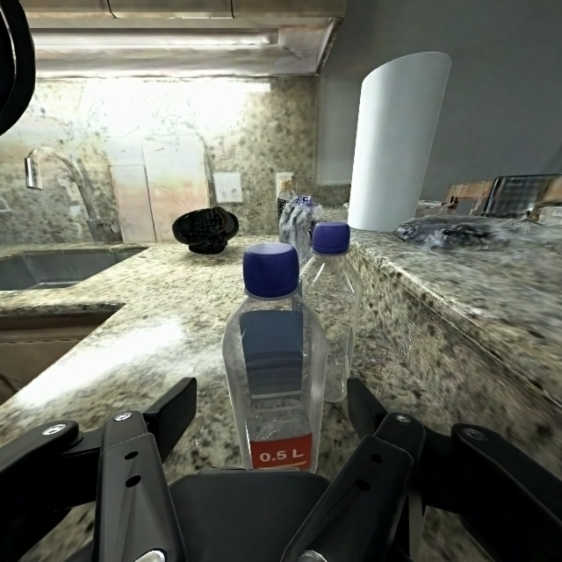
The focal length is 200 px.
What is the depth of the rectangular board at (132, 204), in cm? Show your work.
Real span: about 14.0 cm
Edge pixels: (116, 207), (150, 202)
Span in pixels = sqrt((150 - 116)^2 + (207 - 202)^2) = 34 px
Depth = focal length * real span / span in pixels = 200 * 14.0 / 34 = 82.4 cm
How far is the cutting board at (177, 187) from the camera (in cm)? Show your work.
Real span: about 23.9 cm
Edge pixels: (149, 190), (208, 184)
Span in pixels = sqrt((208 - 149)^2 + (190 - 184)^2) = 59 px
Depth = focal length * real span / span in pixels = 200 * 23.9 / 59 = 81.0 cm
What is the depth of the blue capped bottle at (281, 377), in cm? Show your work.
Real span: about 5.5 cm
Edge pixels: (225, 374), (324, 380)
Span in pixels = sqrt((324 - 225)^2 + (380 - 374)^2) = 99 px
Depth = focal length * real span / span in pixels = 200 * 5.5 / 99 = 11.1 cm
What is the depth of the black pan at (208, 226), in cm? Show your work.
Real span: about 20.8 cm
Edge pixels: (173, 237), (238, 226)
Span in pixels = sqrt((238 - 173)^2 + (237 - 226)^2) = 66 px
Depth = focal length * real span / span in pixels = 200 * 20.8 / 66 = 63.0 cm
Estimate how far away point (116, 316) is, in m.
0.379
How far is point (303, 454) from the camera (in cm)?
13.8
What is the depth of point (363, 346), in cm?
29.4
